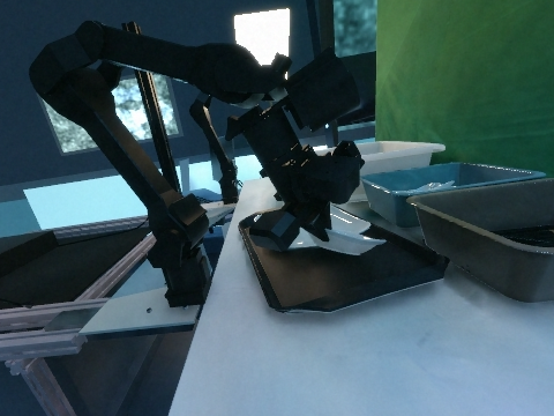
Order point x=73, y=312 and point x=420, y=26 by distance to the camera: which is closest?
Point x=73, y=312.
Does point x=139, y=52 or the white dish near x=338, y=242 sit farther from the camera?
The white dish near x=338, y=242.
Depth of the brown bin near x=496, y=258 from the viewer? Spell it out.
Thirty-two centimetres.
